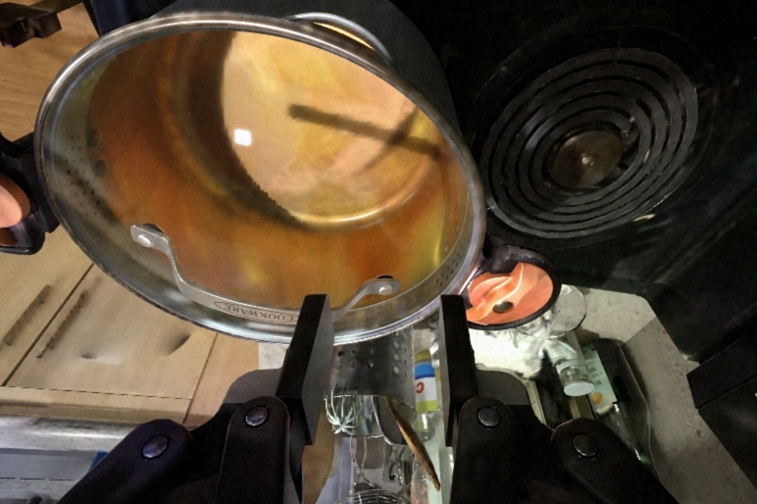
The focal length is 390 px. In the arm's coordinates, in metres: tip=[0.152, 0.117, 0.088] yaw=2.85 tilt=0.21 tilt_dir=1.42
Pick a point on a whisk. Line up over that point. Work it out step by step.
Whisk: at (343, 428)
Spot straight below the gripper: (387, 181)
Error right in the picture ≈ -0.049 m
Error up in the picture ≈ -0.263 m
Picture right, in the arm's axes = (cos(yaw), sin(yaw)) = (cos(2.85), sin(2.85)) = (-0.958, 0.287)
Picture up, in the arm's axes = (-sin(yaw), cos(yaw)) = (-0.287, -0.958)
Move = error right × picture right + error up × picture up = -0.049 × (-0.958, 0.287) + (-0.263) × (-0.287, -0.958) = (0.122, 0.238) m
Target = tip + move = (0.152, 0.117) + (0.122, 0.238) = (0.274, 0.355) m
Distance to move = √(0.122² + 0.238²) = 0.267 m
Lined up to begin with (within 0.02 m)? 0.267 ≥ 0.02, so no
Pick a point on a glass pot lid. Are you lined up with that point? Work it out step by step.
Glass pot lid: at (165, 135)
Spot straight below the gripper: (387, 181)
Error right in the picture ≈ -0.090 m
Error up in the picture ≈ 0.024 m
Picture right, in the arm's axes = (cos(yaw), sin(yaw)) = (cos(2.85), sin(2.85)) = (-0.958, 0.287)
Picture up, in the arm's axes = (-sin(yaw), cos(yaw)) = (-0.287, -0.958)
Move = error right × picture right + error up × picture up = -0.090 × (-0.958, 0.287) + 0.024 × (-0.287, -0.958) = (0.079, -0.049) m
Target = tip + move = (0.152, 0.117) + (0.079, -0.049) = (0.231, 0.068) m
Distance to move = √(0.079² + (-0.049)²) = 0.093 m
Lined up (within 0.02 m)? 0.093 ≥ 0.02, so no
